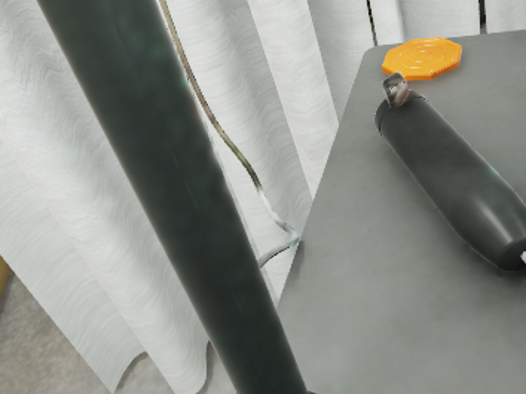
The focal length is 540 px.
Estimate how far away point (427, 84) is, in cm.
45.1
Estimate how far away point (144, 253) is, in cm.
105.9
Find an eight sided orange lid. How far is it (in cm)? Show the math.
Position in the image: (424, 55)
Endpoints: (385, 58), (460, 58)
Size in pixels = 460 - 385 = 75 px
Physical size ≈ 6.3 cm
Distance from the camera = focal length · physical size / size in pixels = 540 · 6.3 / 75 = 45.4 cm
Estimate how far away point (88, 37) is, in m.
0.126
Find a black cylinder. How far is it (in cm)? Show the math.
Position in the image: (427, 139)
Endpoints: (430, 199), (478, 153)
Size in pixels = √((478 - 430)² + (199 - 153)²) = 66 px
Physical size ≈ 3.8 cm
Distance from the camera = focal length · physical size / size in pixels = 540 · 3.8 / 66 = 31.1 cm
